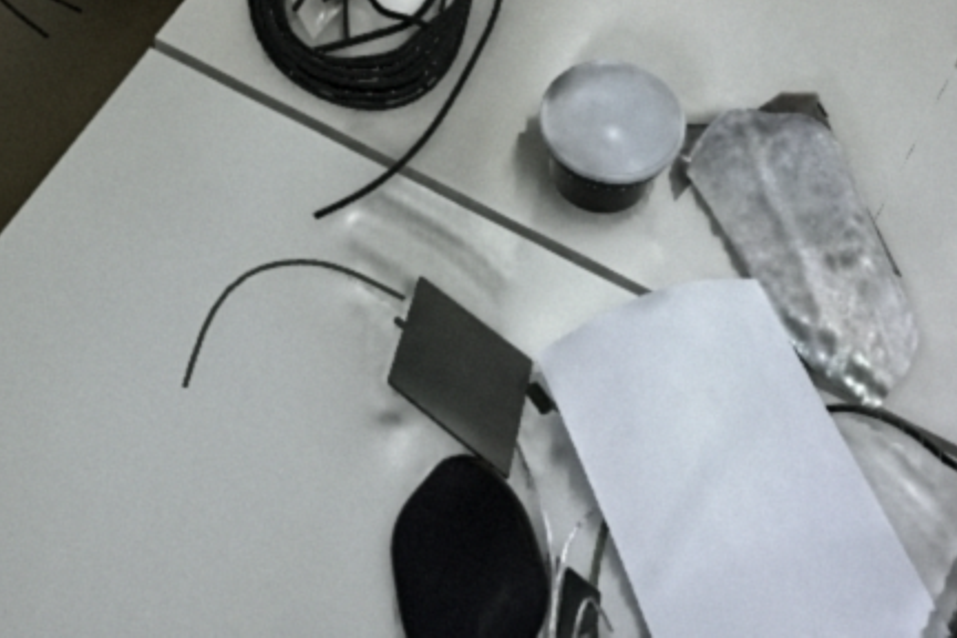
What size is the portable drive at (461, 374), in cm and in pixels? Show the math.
Real size ≈ 12.9 cm
Opposite edges: (392, 320), (520, 420)
Apparent size = √((520 − 392)² + (420 − 320)²) = 162 px
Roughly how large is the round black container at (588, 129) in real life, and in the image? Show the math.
Real size ≈ 12.1 cm
Opposite edges: (556, 188), (653, 73)
Apparent size = √((653 − 556)² + (188 − 73)²) = 150 px
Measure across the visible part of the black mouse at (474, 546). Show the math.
Real size ≈ 10.9 cm
Opposite edges: (389, 546), (539, 546)
Apparent size = 539 − 389 = 150 px
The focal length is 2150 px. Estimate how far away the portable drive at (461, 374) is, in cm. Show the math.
Depth = focal length × real size ÷ apparent size = 2150 × 12.9 ÷ 162 = 171.2 cm
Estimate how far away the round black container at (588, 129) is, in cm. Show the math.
Depth = focal length × real size ÷ apparent size = 2150 × 12.1 ÷ 150 = 173.4 cm
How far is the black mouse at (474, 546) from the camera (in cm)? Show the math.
Depth = focal length × real size ÷ apparent size = 2150 × 10.9 ÷ 150 = 156.2 cm
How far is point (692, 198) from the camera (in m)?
1.75
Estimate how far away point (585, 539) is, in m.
1.58
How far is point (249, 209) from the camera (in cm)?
170.9
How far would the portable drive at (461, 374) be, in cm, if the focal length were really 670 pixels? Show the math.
Depth = focal length × real size ÷ apparent size = 670 × 12.9 ÷ 162 = 53.4 cm
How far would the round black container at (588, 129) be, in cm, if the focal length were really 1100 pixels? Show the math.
Depth = focal length × real size ÷ apparent size = 1100 × 12.1 ÷ 150 = 88.7 cm
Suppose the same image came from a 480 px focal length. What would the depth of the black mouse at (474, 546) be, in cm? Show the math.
Depth = focal length × real size ÷ apparent size = 480 × 10.9 ÷ 150 = 34.9 cm
